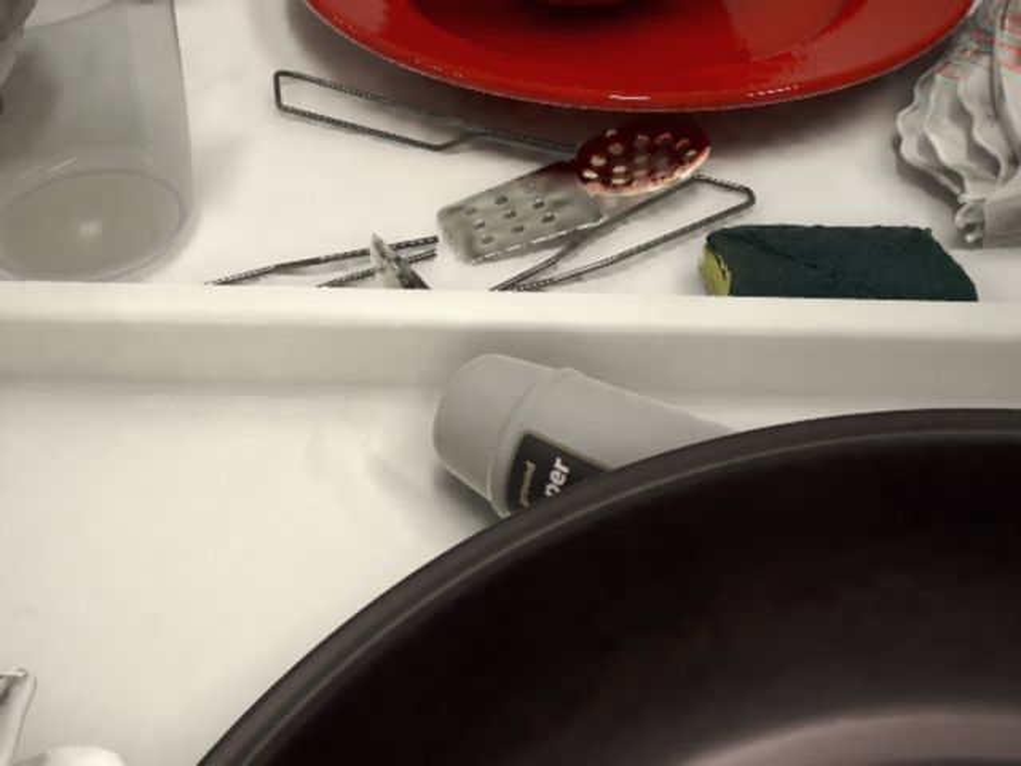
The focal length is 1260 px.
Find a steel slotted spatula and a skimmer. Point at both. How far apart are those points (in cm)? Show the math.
Steel slotted spatula: at (567, 184), depth ≈ 37.9 cm
Skimmer: at (637, 131), depth ≈ 40.6 cm
Offset in the image plane ≈ 3.2 cm
Depth offset = 40.6 - 37.9 = 2.7 cm
Distance = √(offset in the image plane² + depth offset²) = √(3.2² + 2.7²) = 4.2 cm
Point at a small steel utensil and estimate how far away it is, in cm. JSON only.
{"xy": [504, 286], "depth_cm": 35.3}
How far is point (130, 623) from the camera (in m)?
0.271
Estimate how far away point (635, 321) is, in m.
0.305
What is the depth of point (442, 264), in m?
0.365
